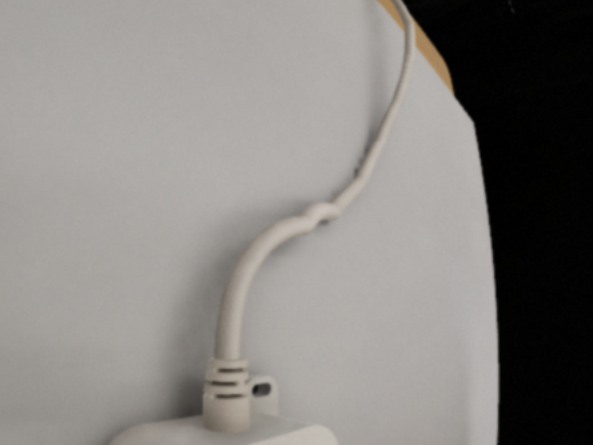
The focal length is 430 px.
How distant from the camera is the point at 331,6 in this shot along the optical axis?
0.237 metres

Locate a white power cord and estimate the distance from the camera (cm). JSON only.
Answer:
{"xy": [249, 255], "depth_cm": 12.3}

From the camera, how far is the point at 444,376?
0.287 m

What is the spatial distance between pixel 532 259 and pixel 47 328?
4.696ft

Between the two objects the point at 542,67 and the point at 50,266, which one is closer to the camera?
the point at 50,266

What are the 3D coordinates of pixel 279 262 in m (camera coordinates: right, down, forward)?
(-0.006, 0.015, 0.159)

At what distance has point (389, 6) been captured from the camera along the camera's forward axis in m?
0.393

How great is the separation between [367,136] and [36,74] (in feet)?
0.600

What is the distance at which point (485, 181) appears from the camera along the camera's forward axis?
1.403 m

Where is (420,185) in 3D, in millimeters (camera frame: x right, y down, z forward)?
(88, -27, 297)

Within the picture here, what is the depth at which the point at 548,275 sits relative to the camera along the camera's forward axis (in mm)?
1198

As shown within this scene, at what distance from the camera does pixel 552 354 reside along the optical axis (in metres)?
1.146

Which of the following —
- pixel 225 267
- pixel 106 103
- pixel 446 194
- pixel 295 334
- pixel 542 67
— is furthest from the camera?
pixel 542 67

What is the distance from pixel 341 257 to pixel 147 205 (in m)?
0.102

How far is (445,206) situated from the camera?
340 mm

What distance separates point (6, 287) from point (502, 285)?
1430 mm

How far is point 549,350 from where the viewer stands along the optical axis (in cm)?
115.7

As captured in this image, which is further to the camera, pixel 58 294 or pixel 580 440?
pixel 580 440
